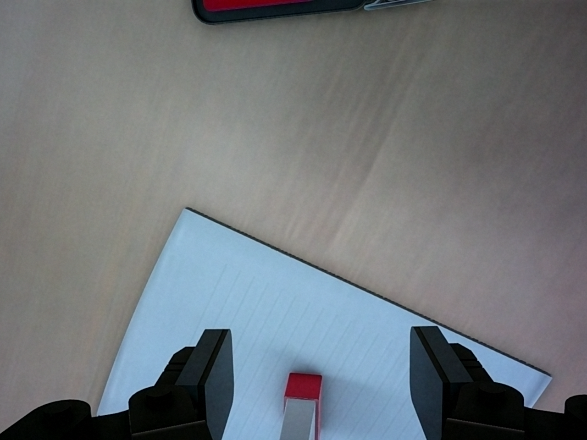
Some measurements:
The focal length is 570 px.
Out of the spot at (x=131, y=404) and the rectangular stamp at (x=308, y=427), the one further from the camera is the rectangular stamp at (x=308, y=427).
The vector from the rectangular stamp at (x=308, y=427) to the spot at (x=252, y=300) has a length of 0.071 metres.
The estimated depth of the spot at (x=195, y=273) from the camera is 0.302 metres.
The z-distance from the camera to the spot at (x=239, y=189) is 0.287 metres.
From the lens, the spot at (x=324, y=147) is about 0.275 metres away.
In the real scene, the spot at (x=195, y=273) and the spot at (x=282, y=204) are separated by 0.061 metres, point to point.
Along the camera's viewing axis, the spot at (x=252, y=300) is 0.303 metres out.
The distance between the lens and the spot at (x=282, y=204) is 0.287 metres.
